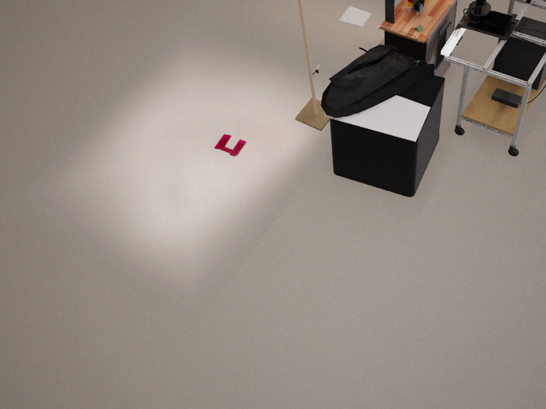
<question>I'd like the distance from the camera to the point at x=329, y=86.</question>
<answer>304 centimeters</answer>
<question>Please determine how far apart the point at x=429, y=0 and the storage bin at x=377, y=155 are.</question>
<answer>88 centimeters</answer>
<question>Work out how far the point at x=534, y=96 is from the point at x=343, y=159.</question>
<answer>105 centimeters</answer>
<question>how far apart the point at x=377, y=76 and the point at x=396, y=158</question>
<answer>40 centimeters</answer>
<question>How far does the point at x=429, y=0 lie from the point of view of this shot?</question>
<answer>321 centimeters</answer>
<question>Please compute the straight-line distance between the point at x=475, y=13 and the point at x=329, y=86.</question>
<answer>76 centimeters</answer>
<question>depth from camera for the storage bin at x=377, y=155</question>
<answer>304 centimeters</answer>
